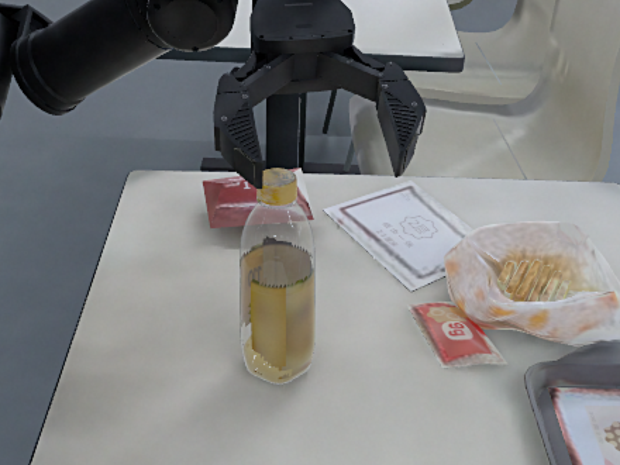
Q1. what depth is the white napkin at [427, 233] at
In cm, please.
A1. Approximately 93.9 cm.

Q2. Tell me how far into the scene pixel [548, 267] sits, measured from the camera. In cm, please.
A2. Approximately 82.6 cm.

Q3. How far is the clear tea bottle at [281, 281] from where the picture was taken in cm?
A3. Approximately 67.4 cm.

